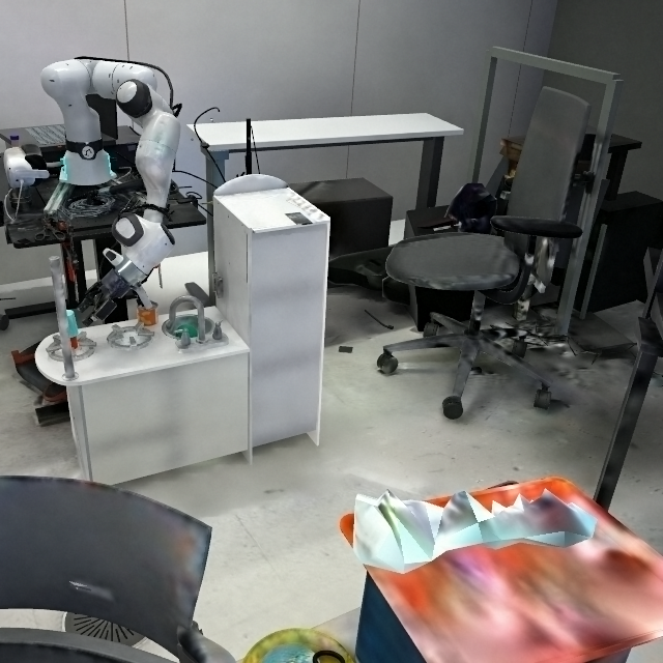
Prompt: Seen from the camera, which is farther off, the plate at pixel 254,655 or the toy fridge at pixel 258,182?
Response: the toy fridge

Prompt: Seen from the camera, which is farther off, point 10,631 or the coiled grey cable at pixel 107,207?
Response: the coiled grey cable at pixel 107,207

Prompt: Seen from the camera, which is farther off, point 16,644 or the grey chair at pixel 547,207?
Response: the grey chair at pixel 547,207

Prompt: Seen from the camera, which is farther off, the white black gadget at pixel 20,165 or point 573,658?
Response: the white black gadget at pixel 20,165

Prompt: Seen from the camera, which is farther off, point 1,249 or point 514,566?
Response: point 1,249

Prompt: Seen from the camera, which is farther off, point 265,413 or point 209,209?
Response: point 209,209

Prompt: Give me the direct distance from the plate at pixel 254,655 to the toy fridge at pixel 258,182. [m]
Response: about 1.52m

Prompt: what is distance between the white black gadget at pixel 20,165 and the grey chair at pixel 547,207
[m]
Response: about 1.76m

